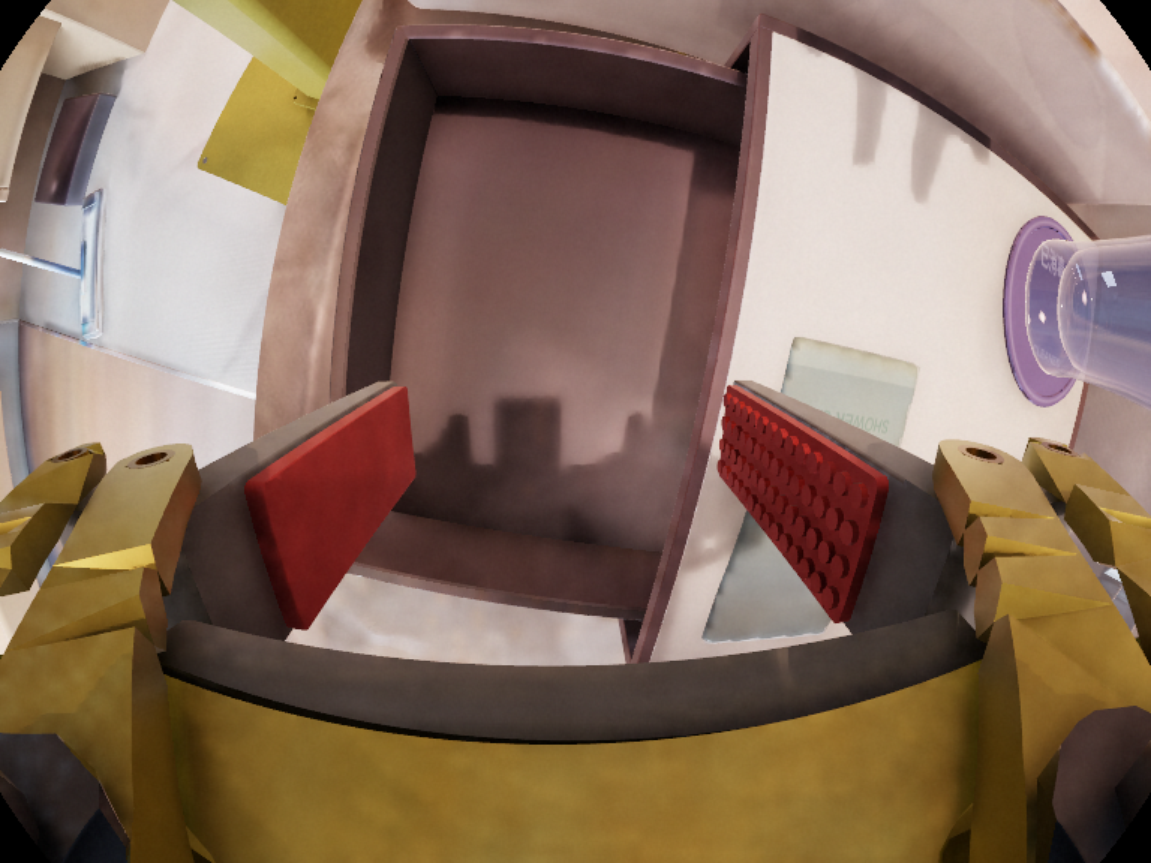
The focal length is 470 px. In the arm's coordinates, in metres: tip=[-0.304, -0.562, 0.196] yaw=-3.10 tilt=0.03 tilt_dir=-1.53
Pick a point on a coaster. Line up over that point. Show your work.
Coaster: pixel (1016, 273)
Where the gripper would land: (563, 365)
Error right in the picture ≈ 0.186 m
Error up in the picture ≈ 0.057 m
Picture right, in the arm's axes = (cos(yaw), sin(yaw)) = (cos(-3.10), sin(-3.10)) = (-0.999, -0.042)
Picture up, in the arm's axes = (-sin(yaw), cos(yaw)) = (0.042, -0.999)
Move = error right × picture right + error up × picture up = 0.186 × (-0.999, -0.042) + 0.057 × (0.042, -0.999) = (-0.183, -0.065) m
Goal = tip + move = (-0.304, -0.562) + (-0.183, -0.065) = (-0.487, -0.627) m
Distance to move = √((-0.183)² + (-0.065)²) = 0.194 m
Lined up before the move (within 0.02 m)? 0.194 ≥ 0.02, so no
